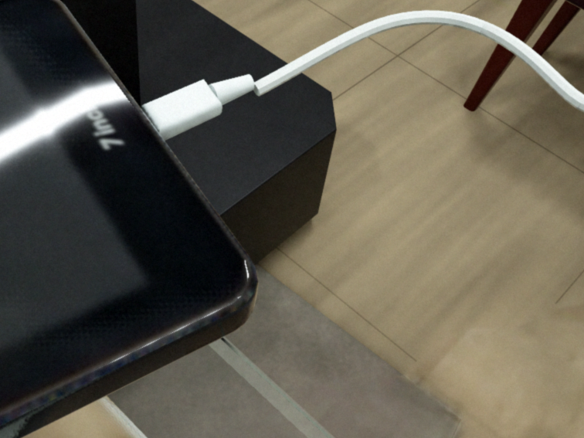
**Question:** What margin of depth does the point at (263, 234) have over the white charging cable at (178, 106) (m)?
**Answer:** 1.04 metres.

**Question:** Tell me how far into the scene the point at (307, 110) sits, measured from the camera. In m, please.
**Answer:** 1.22 metres.

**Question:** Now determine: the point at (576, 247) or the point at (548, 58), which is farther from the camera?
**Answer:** The point at (548, 58).

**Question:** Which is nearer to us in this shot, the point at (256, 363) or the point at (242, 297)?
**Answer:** The point at (242, 297).

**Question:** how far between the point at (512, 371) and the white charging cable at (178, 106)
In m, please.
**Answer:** 1.16 metres.

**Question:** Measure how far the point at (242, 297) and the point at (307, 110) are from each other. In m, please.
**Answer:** 1.09 metres.

